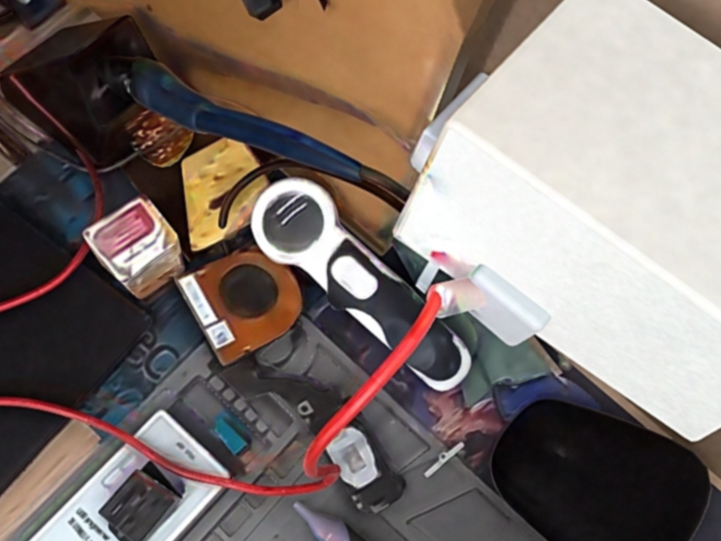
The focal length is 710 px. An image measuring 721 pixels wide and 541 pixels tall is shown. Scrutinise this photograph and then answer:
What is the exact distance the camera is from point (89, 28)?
39.8 centimetres

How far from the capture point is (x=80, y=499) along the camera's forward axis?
340mm

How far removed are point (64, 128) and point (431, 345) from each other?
0.235 meters

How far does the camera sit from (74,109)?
1.211ft

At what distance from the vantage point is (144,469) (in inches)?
13.58

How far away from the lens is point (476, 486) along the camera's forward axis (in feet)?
1.266

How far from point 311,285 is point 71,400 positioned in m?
0.142

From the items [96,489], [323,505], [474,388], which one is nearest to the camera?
[96,489]

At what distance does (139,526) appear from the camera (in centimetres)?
32.2

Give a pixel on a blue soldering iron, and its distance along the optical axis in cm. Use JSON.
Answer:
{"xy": [153, 84], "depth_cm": 33.8}

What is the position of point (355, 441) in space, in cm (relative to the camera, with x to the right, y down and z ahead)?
(-0.3, 9.0, 37.6)

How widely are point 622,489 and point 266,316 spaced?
20.6 centimetres

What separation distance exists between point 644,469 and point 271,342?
208 mm

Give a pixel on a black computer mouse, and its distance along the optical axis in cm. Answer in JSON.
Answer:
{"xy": [638, 498], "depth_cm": 37.1}

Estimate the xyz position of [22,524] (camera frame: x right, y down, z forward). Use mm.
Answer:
(-166, 125, 349)

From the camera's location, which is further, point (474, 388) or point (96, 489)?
point (474, 388)

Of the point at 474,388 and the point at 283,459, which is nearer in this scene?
the point at 283,459

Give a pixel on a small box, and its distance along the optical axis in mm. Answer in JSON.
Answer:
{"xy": [150, 258], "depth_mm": 347}

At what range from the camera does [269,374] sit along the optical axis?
0.388 metres

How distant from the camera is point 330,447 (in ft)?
1.226
